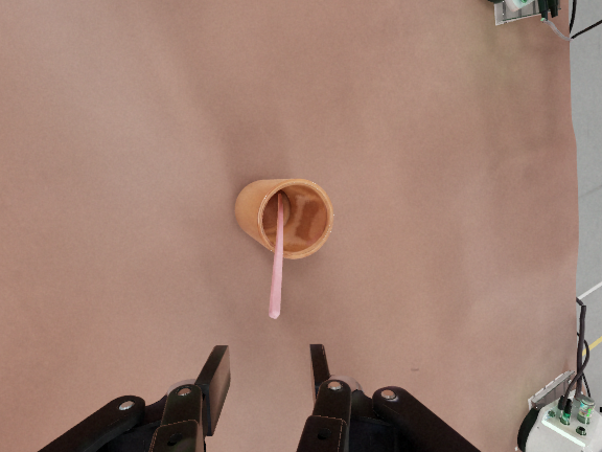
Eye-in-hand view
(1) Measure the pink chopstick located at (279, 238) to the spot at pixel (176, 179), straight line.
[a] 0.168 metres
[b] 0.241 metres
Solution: [a]
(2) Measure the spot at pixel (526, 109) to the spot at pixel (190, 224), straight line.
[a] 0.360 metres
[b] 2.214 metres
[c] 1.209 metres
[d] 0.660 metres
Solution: [d]
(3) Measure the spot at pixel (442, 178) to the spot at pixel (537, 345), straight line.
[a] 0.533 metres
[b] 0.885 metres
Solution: [a]
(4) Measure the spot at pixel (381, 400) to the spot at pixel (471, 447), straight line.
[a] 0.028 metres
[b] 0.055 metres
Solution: [a]
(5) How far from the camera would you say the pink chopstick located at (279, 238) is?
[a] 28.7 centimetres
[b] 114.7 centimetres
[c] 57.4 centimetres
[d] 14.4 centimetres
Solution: [a]
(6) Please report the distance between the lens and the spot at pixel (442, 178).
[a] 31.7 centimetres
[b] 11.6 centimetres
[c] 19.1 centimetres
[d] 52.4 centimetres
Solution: [d]
